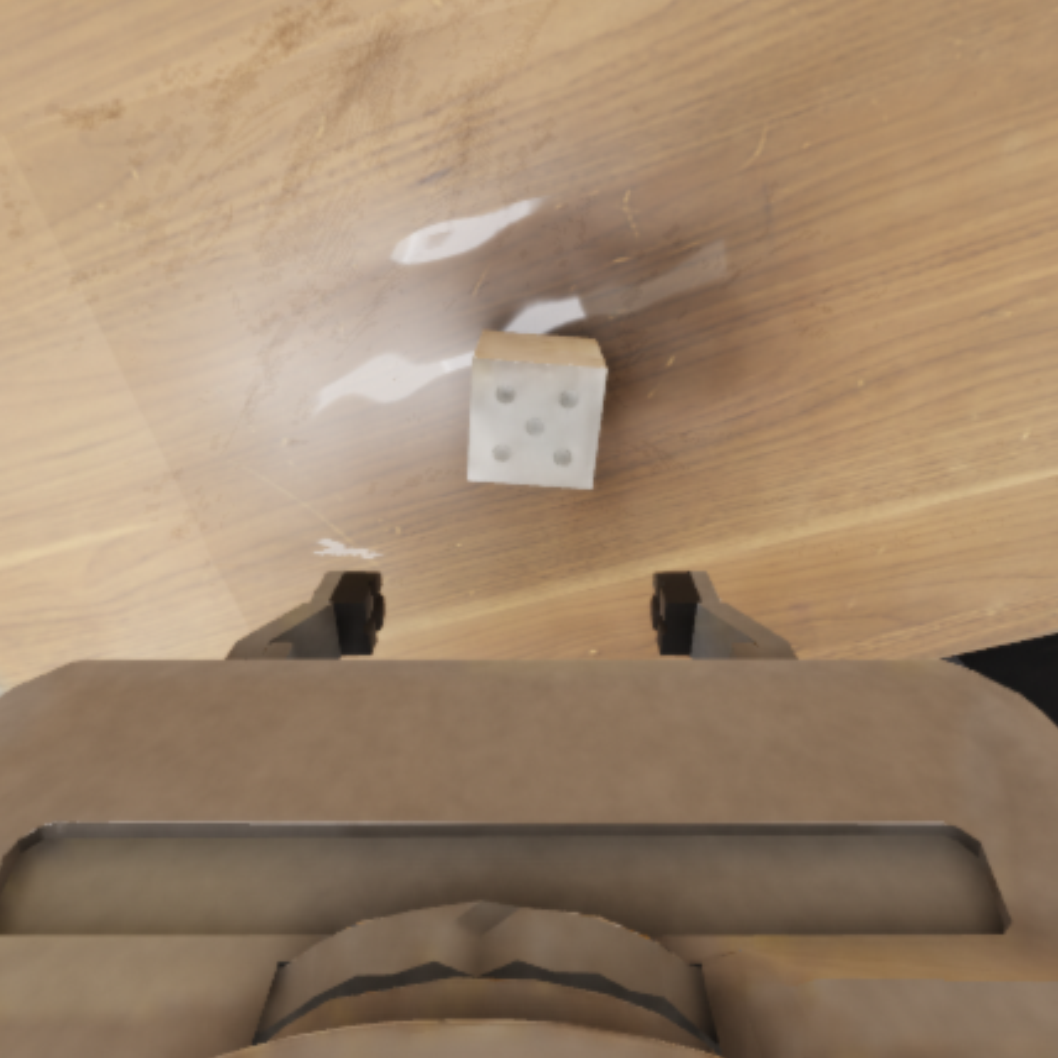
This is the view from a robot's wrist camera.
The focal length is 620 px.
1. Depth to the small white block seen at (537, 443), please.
~0.255 meters.
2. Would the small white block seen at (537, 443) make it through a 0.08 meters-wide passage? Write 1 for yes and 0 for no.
1
